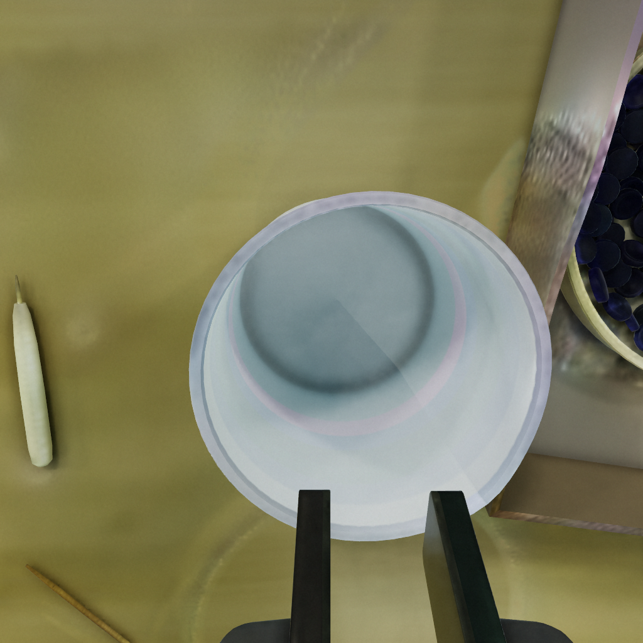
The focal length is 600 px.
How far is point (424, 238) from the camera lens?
11.19 inches

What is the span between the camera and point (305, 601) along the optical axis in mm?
101

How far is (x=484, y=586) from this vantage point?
10.4 cm

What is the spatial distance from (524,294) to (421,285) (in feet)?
0.442

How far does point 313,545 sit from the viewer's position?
4.38 inches

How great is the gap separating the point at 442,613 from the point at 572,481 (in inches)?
8.97

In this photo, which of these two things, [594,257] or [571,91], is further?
[594,257]

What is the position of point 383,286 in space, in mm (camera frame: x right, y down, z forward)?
(33, -19, 320)

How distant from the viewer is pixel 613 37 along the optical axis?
9.43 inches

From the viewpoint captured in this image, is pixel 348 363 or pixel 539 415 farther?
pixel 348 363

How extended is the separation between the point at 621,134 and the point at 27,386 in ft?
1.068

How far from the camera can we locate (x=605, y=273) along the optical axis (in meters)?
0.309

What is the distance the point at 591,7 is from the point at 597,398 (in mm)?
196

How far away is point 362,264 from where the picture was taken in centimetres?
31.7

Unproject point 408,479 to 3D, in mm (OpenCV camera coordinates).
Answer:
(33, 60, 228)

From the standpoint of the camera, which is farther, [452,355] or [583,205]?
[452,355]

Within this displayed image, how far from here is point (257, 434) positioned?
9.24 inches
